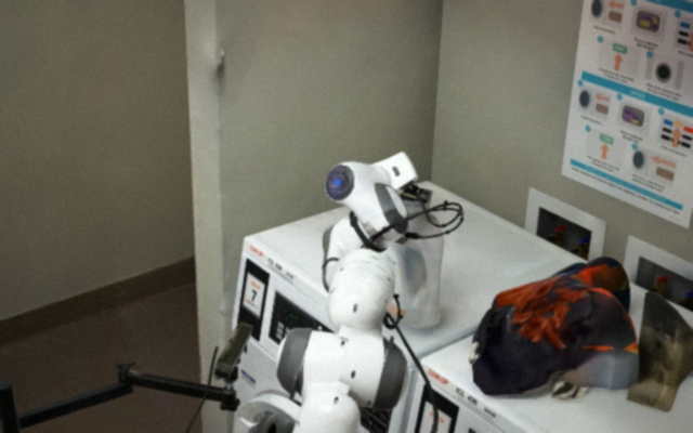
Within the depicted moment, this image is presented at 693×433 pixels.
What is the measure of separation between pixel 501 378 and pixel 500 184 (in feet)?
3.334

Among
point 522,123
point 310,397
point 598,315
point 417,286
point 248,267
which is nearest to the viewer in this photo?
point 310,397

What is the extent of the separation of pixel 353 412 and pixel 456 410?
0.597 metres

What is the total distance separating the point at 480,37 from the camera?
9.731 feet

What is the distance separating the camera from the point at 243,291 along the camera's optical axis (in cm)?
275.6

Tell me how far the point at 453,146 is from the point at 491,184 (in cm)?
18.0

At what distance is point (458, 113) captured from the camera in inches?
122.73

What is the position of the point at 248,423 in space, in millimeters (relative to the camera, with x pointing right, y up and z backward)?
(-261, -551, -2782)

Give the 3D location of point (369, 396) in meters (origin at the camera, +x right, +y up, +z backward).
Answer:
(0.037, -0.289, -1.676)

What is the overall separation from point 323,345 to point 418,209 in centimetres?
65.7

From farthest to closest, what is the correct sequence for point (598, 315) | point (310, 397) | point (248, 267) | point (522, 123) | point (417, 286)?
1. point (522, 123)
2. point (248, 267)
3. point (417, 286)
4. point (598, 315)
5. point (310, 397)

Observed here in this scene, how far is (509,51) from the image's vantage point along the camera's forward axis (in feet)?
9.485

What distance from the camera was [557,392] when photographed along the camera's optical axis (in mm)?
2138

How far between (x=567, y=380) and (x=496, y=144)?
102.7cm

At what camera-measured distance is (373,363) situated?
1.675m

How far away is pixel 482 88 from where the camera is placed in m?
3.011

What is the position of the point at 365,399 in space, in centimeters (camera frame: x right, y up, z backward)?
(3.0, -29.5, -168.1)

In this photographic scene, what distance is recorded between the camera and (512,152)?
2.980 meters

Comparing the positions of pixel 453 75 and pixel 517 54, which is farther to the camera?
pixel 453 75

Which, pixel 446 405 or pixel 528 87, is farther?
pixel 528 87

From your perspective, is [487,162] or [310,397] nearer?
[310,397]

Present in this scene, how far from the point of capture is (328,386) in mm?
1658

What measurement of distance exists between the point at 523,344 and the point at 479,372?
0.357 feet
